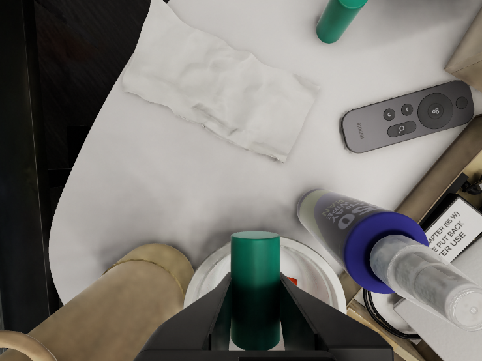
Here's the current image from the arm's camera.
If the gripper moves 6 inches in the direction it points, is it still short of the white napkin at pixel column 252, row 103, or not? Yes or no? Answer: no
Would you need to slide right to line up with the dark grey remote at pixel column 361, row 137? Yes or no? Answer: yes
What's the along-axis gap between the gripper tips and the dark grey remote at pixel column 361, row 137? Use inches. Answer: Around 4.2 inches to go.
